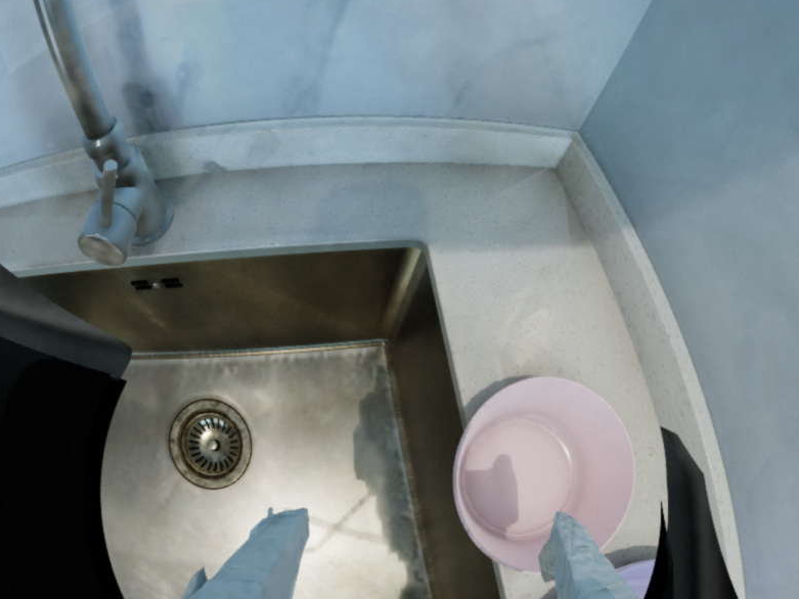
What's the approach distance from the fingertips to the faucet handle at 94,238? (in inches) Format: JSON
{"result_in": 2.7}

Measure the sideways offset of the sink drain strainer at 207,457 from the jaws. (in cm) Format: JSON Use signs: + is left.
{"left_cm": 27.5}

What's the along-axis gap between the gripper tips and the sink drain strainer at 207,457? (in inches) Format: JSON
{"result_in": 9.6}

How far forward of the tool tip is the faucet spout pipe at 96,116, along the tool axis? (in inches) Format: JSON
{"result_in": 2.0}

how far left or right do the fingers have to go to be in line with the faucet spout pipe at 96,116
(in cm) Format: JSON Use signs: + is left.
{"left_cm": 21.1}

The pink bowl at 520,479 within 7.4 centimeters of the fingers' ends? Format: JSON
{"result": false}

